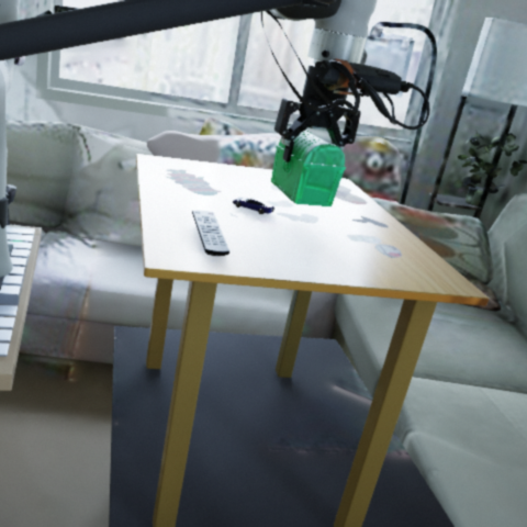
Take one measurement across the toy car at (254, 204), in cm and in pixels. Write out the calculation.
Actual span: about 7.6 cm
Edge pixels: (235, 199), (274, 210)
Span in the image = sqrt((274 - 235)^2 + (210 - 199)^2) = 41 px
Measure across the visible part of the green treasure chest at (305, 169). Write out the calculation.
Actual span: about 12.3 cm
Edge pixels: (294, 202), (318, 137)
Span in the image = sqrt((318 - 294)^2 + (202 - 137)^2) = 69 px
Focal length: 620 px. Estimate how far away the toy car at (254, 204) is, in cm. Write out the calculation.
Depth = focal length * actual span / span in the image = 620 * 7.6 / 41 = 114.9 cm
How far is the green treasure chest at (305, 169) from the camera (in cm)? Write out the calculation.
Depth = focal length * actual span / span in the image = 620 * 12.3 / 69 = 110.5 cm
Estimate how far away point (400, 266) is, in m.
0.967
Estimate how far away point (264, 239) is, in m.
0.985
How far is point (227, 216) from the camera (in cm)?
106.2
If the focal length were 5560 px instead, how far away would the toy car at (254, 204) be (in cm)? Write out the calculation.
Depth = focal length * actual span / span in the image = 5560 * 7.6 / 41 = 1030.6 cm
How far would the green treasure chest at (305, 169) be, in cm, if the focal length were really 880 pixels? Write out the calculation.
Depth = focal length * actual span / span in the image = 880 * 12.3 / 69 = 156.9 cm
